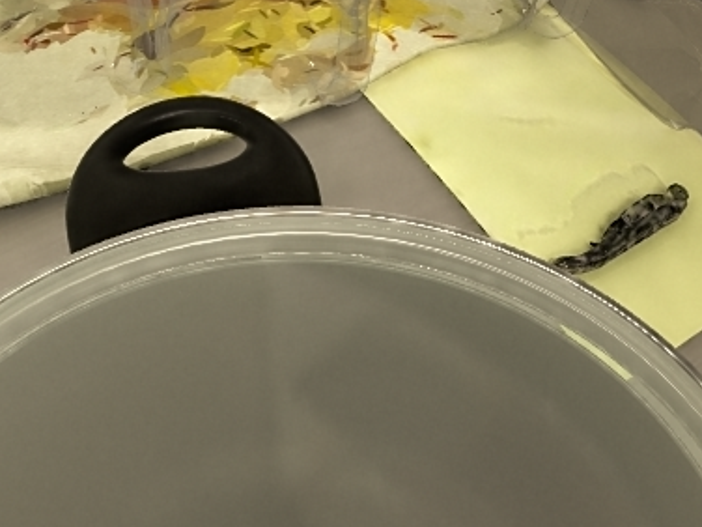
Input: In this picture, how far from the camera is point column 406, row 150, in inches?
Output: 14.6 in
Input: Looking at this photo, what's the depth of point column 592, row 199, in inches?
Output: 14.1 in
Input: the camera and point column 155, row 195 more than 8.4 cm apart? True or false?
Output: true
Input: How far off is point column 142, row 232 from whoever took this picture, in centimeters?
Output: 15.9 cm
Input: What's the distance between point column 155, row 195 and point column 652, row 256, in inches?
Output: 10.6 in
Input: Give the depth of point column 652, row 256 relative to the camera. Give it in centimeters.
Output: 33.7 cm
